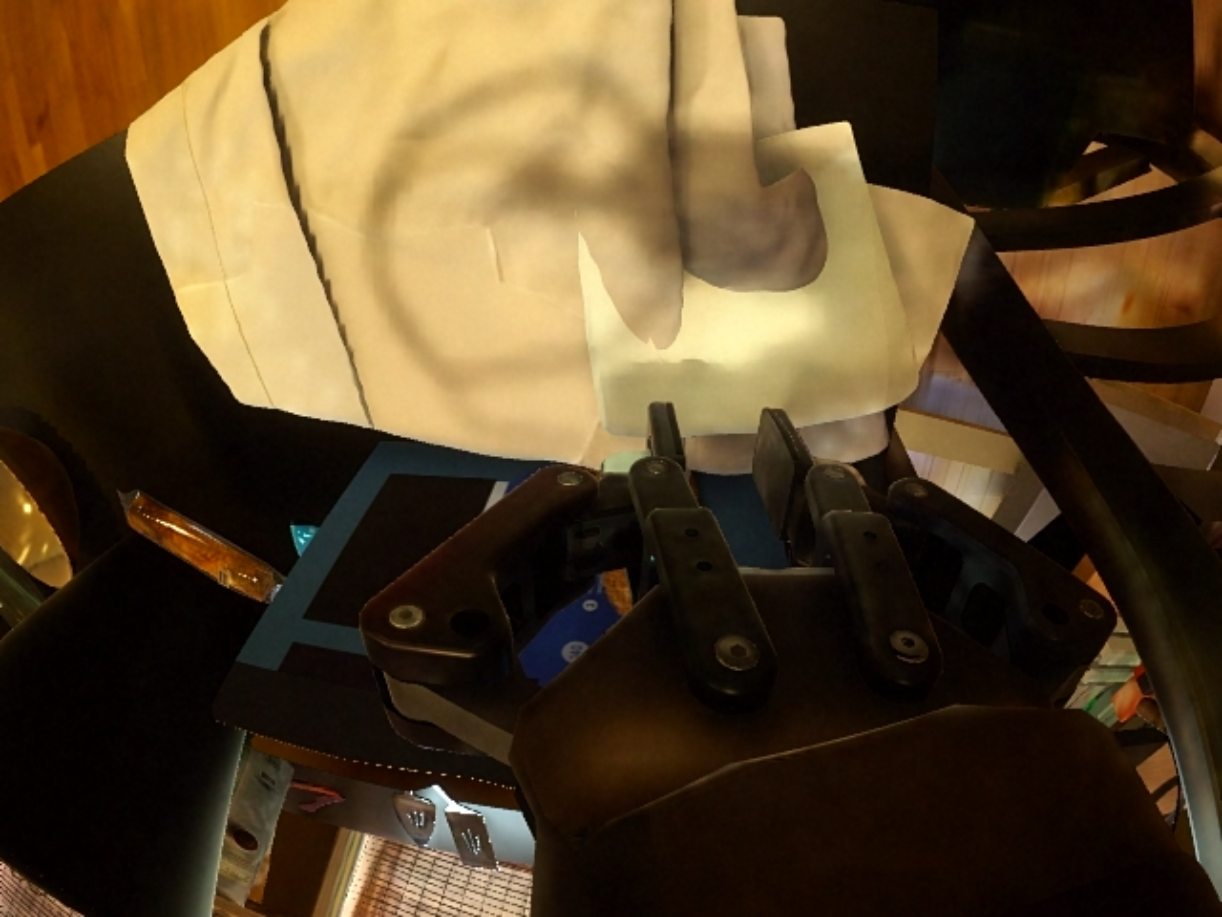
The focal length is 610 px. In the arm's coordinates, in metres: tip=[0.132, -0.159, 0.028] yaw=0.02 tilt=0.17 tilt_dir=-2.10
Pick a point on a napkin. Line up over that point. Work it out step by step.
Napkin: at (760, 360)
Going straight down, the gripper lands at: (708, 346)
Error right in the picture ≈ 0.019 m
Error up in the picture ≈ 0.001 m
Picture right, in the arm's axes = (cos(yaw), sin(yaw)) = (cos(0.02), sin(0.02)) = (1.000, 0.020)
Picture up, in the arm's axes = (-sin(yaw), cos(yaw)) = (-0.020, 1.000)
Move = error right * picture right + error up * picture up = 0.019 * (1.000, 0.020) + 0.001 * (-0.020, 1.000) = (0.019, 0.001) m
New position = tip + move = (0.132, -0.159) + (0.019, 0.001) = (0.151, -0.158) m
Length of the move = sqrt(0.019^2 + 0.001^2) = 0.019 m
Already lined up (within 0.02 m)? 0.019 < 0.02, so yes
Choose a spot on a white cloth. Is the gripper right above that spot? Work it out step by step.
White cloth: at (388, 283)
Going straight down, the gripper lands at: (708, 346)
Error right in the picture ≈ -0.127 m
Error up in the picture ≈ 0.016 m
Picture right, in the arm's axes = (cos(yaw), sin(yaw)) = (cos(0.02), sin(0.02)) = (1.000, 0.020)
Picture up, in the arm's axes = (-sin(yaw), cos(yaw)) = (-0.020, 1.000)
Move = error right * picture right + error up * picture up = -0.127 * (1.000, 0.020) + 0.016 * (-0.020, 1.000) = (-0.127, 0.013) m
New position = tip + move = (0.132, -0.159) + (-0.127, 0.013) = (0.005, -0.146) m
Length of the move = sqrt((-0.127)^2 + 0.013^2) = 0.128 m
Lined up (within 0.02 m)? 0.128 >= 0.02, so no
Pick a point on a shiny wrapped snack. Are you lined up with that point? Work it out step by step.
Shiny wrapped snack: at (207, 553)
Going straight down, the gripper lands at: (708, 346)
Error right in the picture ≈ -0.314 m
Error up in the picture ≈ -0.176 m
Picture right, in the arm's axes = (cos(yaw), sin(yaw)) = (cos(0.02), sin(0.02)) = (1.000, 0.020)
Picture up, in the arm's axes = (-sin(yaw), cos(yaw)) = (-0.020, 1.000)
Move = error right * picture right + error up * picture up = -0.314 * (1.000, 0.020) + (-0.176) * (-0.020, 1.000) = (-0.310, -0.182) m
New position = tip + move = (0.132, -0.159) + (-0.310, -0.182) = (-0.178, -0.341) m
Length of the move = sqrt((-0.310)^2 + (-0.182)^2) = 0.359 m
Lined up (within 0.02 m)? 0.359 >= 0.02, so no
